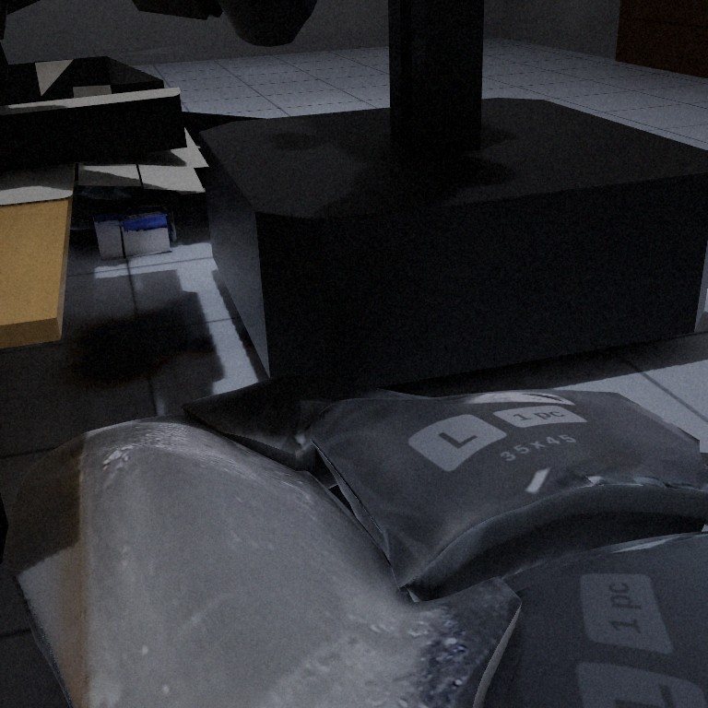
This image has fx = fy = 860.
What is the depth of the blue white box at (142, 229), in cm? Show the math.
Actual size ~ 15.2 cm
Endpoints: (97, 237), (174, 225)
Apparent size = sqrt((174 - 97)**2 + (237 - 225)**2) = 78 px
Depth = focal length * actual size / apparent size = 860 * 15.2 / 78 = 167.6 cm
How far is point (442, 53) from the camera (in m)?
1.104
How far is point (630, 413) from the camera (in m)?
0.834
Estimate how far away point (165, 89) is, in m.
0.961
